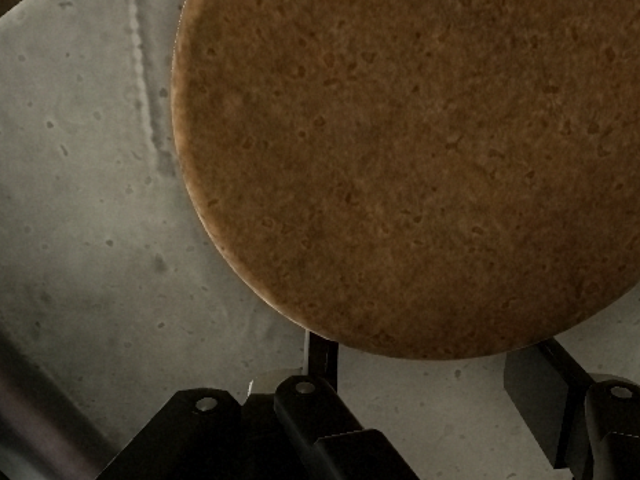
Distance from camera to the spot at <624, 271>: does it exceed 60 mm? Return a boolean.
true
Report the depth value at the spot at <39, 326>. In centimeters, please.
Close to 17.4 cm.
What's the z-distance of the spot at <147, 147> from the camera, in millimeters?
154 mm, roughly.
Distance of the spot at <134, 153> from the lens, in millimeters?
Its depth is about 155 mm.
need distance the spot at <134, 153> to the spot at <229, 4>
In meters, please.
It comes to 0.056 m.
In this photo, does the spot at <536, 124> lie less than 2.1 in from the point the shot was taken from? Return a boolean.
false
